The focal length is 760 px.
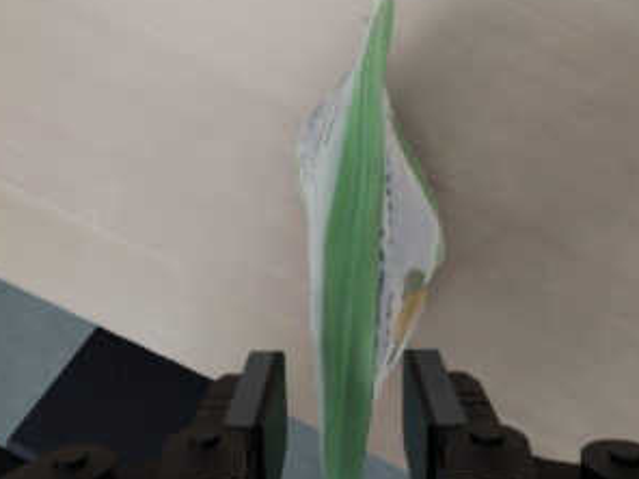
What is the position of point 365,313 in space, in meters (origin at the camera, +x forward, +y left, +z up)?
(0.141, -0.009, -0.014)

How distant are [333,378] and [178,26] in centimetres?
18.7

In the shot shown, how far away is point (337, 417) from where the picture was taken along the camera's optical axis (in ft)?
0.53

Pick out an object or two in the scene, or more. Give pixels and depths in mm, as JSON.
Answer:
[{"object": "green white snack bag", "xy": [357, 206], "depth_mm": 152}]

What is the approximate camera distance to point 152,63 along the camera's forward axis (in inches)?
12.18

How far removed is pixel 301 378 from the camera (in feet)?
1.24

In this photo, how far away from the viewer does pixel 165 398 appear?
53.2 cm

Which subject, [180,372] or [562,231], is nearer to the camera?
[562,231]

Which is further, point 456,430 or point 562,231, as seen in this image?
point 562,231

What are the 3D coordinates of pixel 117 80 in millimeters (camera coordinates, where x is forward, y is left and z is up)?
(317, 84, 66)

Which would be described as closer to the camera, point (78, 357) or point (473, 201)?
point (473, 201)

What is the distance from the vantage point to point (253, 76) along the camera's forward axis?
11.90 inches

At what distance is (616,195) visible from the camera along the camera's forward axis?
0.29 meters

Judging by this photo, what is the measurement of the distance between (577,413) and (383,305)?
0.19m

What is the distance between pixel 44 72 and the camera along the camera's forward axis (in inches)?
12.70

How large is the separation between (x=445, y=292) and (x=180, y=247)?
0.12m

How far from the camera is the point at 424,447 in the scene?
0.12 m

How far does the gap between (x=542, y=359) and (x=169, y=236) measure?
0.18 meters
